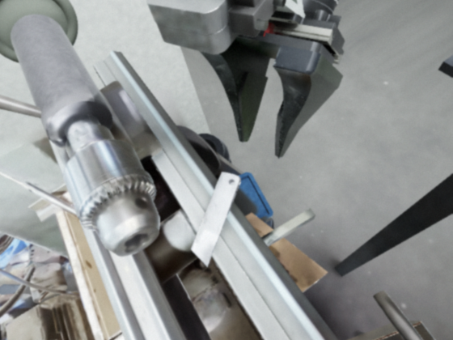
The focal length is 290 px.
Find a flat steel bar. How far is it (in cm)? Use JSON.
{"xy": [222, 201], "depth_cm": 28.9}
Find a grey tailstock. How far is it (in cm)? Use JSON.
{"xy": [59, 74], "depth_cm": 23.0}
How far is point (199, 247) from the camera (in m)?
0.278
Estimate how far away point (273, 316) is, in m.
0.239
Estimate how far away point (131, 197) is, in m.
0.173
